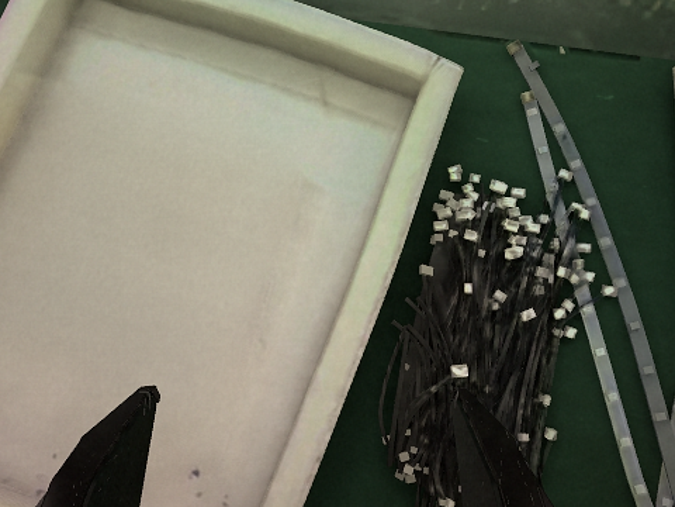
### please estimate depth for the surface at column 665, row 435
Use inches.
11.3 inches

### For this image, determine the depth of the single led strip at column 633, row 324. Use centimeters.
29.9 centimeters

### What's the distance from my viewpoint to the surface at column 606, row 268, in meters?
0.310 meters

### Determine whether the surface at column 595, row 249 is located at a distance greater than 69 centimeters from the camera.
No

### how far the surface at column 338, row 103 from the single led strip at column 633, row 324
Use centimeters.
23.9 centimeters

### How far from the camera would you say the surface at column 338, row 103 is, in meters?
0.315 meters

